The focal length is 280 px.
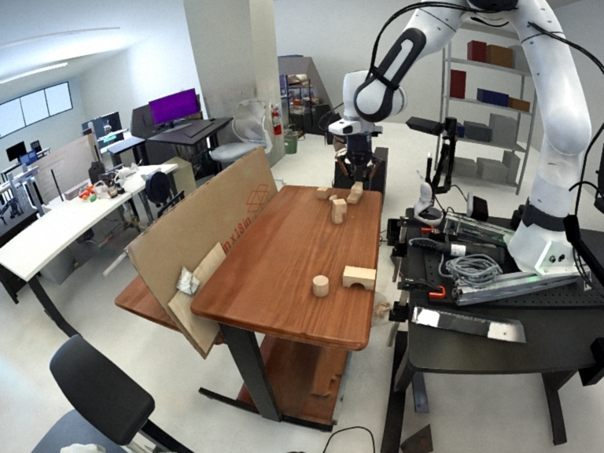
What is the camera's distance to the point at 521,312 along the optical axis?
0.457 m

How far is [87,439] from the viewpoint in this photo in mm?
392

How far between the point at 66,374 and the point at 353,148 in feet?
2.781

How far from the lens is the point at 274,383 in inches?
40.16

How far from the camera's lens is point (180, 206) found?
1.810 ft

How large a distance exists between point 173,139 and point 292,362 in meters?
1.926

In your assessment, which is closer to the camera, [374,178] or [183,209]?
[183,209]

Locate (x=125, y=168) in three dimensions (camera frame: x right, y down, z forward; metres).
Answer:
(-1.346, -0.441, 1.791)

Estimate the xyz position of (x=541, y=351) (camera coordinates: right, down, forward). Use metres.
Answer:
(0.473, 0.248, 0.363)

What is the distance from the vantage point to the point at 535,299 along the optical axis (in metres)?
0.464

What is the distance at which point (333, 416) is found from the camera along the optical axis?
2.865 feet

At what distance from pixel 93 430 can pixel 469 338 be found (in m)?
0.895

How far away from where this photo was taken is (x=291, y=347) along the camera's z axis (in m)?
1.182

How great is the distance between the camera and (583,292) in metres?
0.435

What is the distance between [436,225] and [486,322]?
38.9cm

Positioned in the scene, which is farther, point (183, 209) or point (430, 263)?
point (430, 263)

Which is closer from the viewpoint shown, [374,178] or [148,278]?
[148,278]
